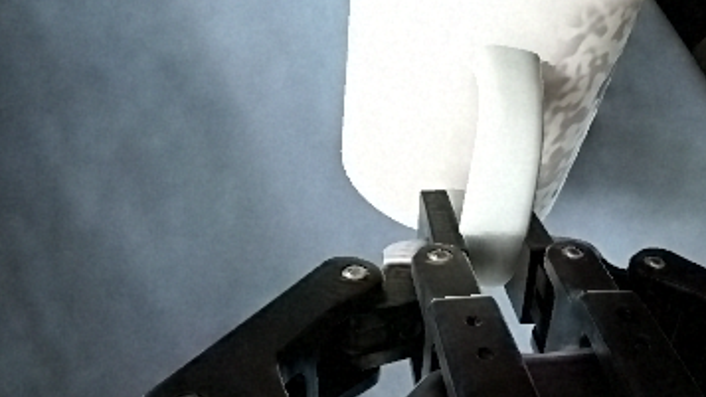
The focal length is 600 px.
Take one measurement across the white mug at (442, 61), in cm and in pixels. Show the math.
True size ≈ 8.4 cm
Opposite edges: (350, 23), (591, 124)
Apparent size = √((591 - 350)² + (124 - 23)²) = 261 px
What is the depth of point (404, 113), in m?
0.180
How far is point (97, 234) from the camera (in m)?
0.256
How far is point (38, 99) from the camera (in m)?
0.268
